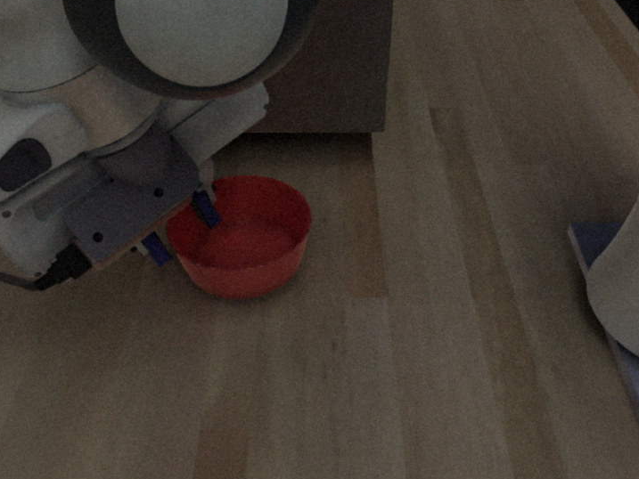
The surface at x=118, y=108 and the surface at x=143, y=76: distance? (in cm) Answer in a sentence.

The distance separating the surface at x=118, y=108 and the surface at x=143, y=76 is roughly 11.2cm.

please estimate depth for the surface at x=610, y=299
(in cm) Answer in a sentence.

From the lens, the surface at x=610, y=299 is about 48.7cm away.

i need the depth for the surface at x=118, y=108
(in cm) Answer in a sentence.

Measured from the camera, the surface at x=118, y=108 is 36.7cm away.

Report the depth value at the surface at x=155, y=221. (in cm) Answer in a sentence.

From the lens, the surface at x=155, y=221 is about 41.5cm away.

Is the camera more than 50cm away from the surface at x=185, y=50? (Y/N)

N

